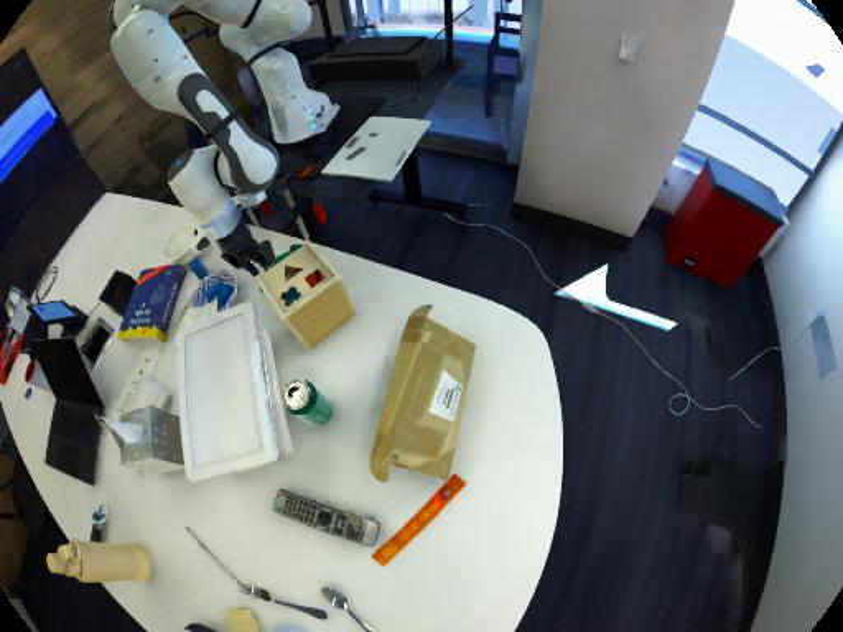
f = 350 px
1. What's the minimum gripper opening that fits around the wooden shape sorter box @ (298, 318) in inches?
5.4 inches
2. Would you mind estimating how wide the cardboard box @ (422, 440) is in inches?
5.3 inches
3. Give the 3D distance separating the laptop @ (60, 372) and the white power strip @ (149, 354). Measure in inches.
14.3 inches
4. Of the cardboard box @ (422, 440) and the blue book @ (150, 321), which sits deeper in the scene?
the blue book
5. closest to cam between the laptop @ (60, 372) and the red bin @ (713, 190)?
the laptop
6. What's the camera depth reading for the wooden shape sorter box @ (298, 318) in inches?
24.7 inches
